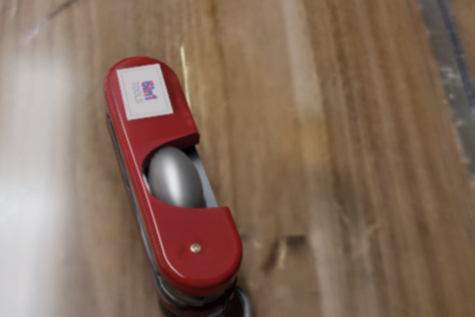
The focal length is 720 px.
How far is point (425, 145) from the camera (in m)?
0.346
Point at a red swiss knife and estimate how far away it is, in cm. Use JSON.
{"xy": [191, 255], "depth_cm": 25.7}
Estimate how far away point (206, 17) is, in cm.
36.9
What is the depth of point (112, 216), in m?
0.300
